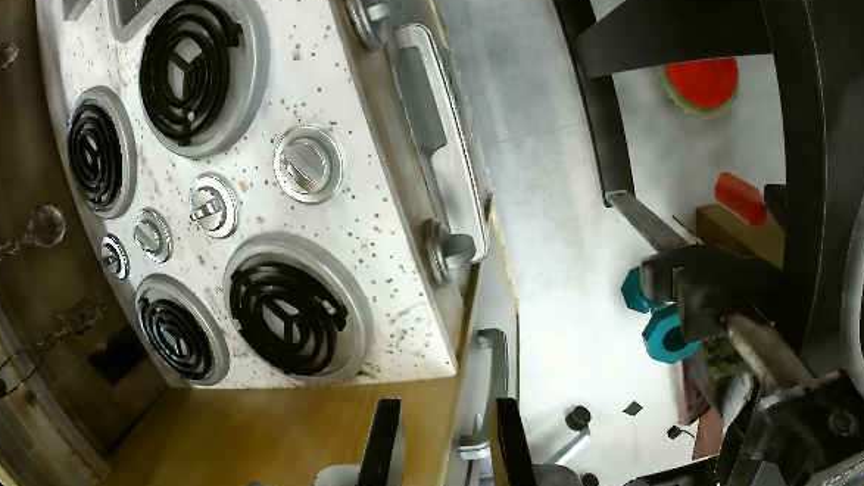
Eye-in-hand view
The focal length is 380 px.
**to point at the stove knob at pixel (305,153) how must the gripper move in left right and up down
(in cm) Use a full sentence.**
The alignment correction needed for the stove knob at pixel (305,153) in the tool frame is 8.7 centimetres to the left and 7.7 centimetres up.

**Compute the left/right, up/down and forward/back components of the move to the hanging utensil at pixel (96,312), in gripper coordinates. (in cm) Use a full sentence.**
The hand-frame displacement from the fingertips to the hanging utensil at pixel (96,312) is 34.5 centimetres to the left, 4.6 centimetres down and 13.6 centimetres forward.

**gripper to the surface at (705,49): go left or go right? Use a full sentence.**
From the hand's current position, the surface at (705,49) is to the right.

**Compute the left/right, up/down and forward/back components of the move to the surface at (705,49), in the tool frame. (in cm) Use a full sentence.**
Using the gripper's own axes, the move from the fingertips to the surface at (705,49) is 18.3 centimetres to the right, 16.3 centimetres up and 14.3 centimetres forward.

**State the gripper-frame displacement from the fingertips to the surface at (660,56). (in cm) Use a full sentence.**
The move that takes the tool tip to the surface at (660,56), in its own frame, is 19.6 centimetres to the right, 17.4 centimetres up and 23.3 centimetres forward.

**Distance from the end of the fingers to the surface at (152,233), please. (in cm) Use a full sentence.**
From the fingertips, the distance to the surface at (152,233) comes to 30.9 centimetres.

